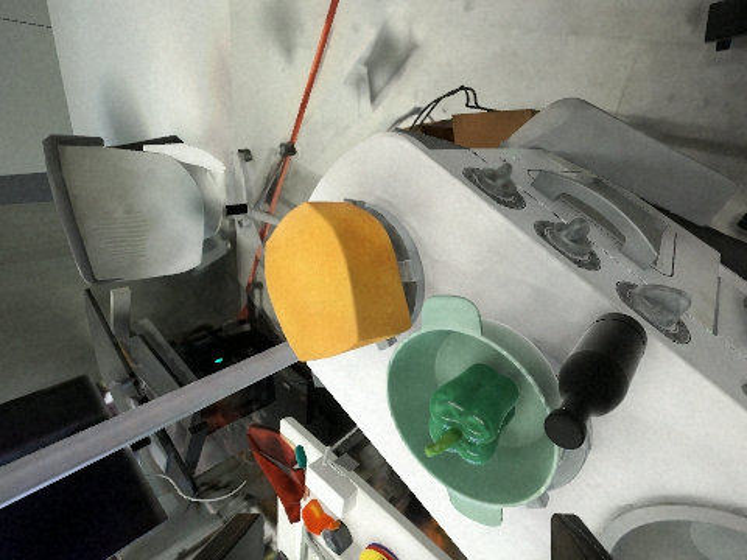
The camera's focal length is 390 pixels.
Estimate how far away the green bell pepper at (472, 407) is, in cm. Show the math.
Physical span ≈ 5.9 cm
Opposite edges: (464, 458), (480, 362)
Apparent span = √((480 − 464)² + (458 − 362)²) = 97 px
Distance = focal length × physical span ÷ apparent span = 390 × 5.9 ÷ 97 = 23.7 cm
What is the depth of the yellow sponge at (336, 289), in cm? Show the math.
Physical span ≈ 11.4 cm
Opposite edges: (309, 202), (355, 349)
Apparent span = √((355 − 309)² + (349 − 202)²) = 154 px
Distance = focal length × physical span ÷ apparent span = 390 × 11.4 ÷ 154 = 28.9 cm
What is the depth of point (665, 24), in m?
0.88
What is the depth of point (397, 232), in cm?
32.1
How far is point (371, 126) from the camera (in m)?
1.49
